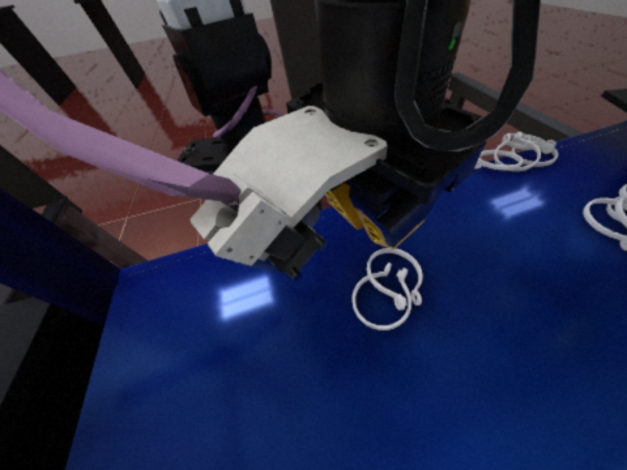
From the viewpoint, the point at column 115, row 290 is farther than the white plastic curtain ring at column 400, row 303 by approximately 72 millimetres.
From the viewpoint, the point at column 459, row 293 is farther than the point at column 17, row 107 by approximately 129 millimetres.
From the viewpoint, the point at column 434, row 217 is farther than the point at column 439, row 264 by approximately 33 millimetres.
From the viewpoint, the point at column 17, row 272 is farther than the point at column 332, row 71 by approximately 116 millimetres.
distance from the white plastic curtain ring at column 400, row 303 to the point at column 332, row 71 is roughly 151 millimetres
